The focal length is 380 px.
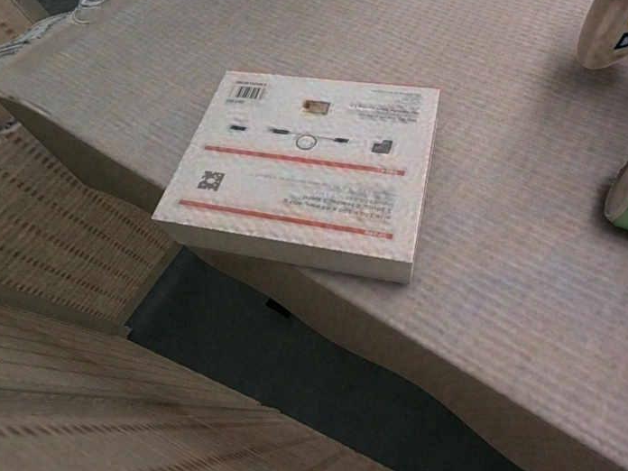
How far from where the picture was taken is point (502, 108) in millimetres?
350

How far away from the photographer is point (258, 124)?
0.329 metres

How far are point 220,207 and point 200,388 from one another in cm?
60.6

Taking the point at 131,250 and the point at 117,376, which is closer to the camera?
the point at 117,376

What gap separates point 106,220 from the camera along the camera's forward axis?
90.5 centimetres

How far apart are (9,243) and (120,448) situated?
63.0 centimetres

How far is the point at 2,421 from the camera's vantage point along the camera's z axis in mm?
251

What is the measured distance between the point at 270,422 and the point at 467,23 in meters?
0.720

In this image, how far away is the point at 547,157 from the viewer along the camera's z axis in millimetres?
318

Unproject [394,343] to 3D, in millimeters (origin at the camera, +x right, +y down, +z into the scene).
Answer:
(68, 89, 313)

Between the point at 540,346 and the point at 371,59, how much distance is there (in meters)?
0.326

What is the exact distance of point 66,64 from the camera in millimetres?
490

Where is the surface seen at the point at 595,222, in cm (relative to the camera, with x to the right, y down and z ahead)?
(22.6, -1.1, 28.5)

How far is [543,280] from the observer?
0.273 meters

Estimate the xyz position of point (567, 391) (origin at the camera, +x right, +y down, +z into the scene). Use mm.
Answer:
(167, 102, 239)

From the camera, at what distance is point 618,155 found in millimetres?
307

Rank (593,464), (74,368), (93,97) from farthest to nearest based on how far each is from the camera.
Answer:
1. (74,368)
2. (93,97)
3. (593,464)

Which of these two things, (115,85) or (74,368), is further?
(74,368)

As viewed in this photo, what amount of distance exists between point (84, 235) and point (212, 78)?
0.599m

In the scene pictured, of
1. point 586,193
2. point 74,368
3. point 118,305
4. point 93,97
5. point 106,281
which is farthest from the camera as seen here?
point 118,305

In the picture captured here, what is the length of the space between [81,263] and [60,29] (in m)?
0.524

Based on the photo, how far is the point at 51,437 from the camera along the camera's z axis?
260 millimetres

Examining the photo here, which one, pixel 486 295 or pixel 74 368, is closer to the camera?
pixel 486 295
